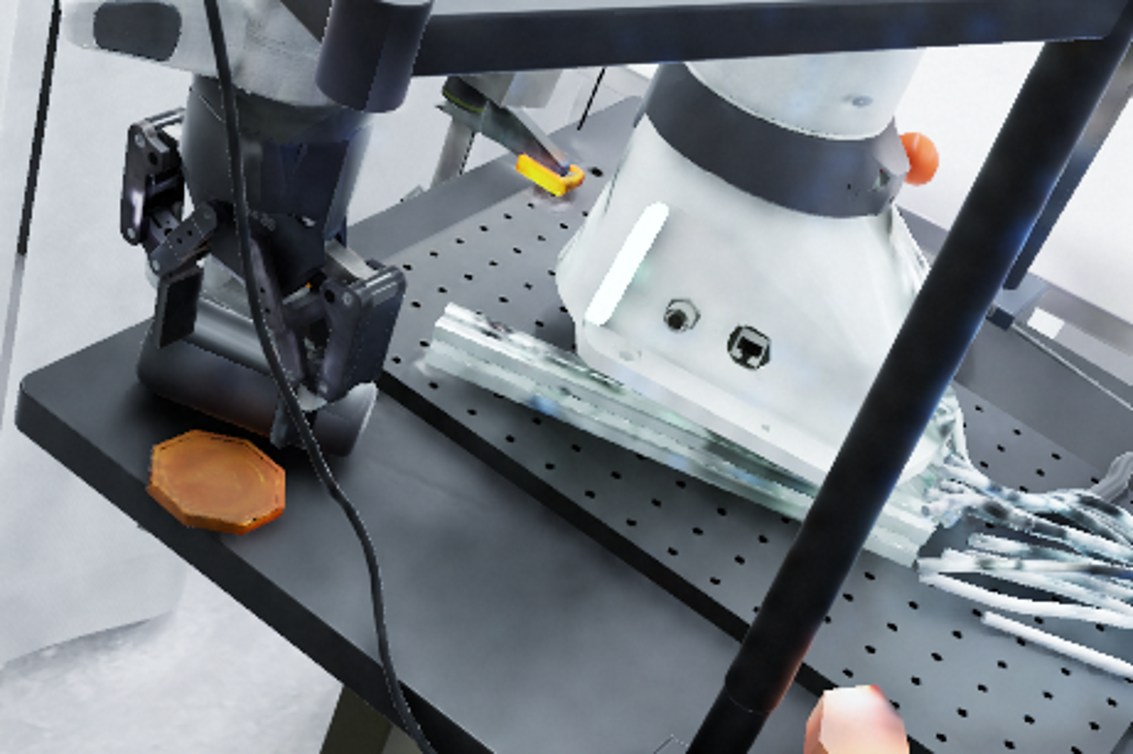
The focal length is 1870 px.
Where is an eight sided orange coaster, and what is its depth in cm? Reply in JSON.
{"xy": [254, 487], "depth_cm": 87.8}
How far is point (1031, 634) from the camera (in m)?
0.927
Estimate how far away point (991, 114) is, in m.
1.705
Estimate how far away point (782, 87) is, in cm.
85.9
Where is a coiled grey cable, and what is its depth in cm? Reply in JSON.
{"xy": [1011, 504], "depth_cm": 98.6}
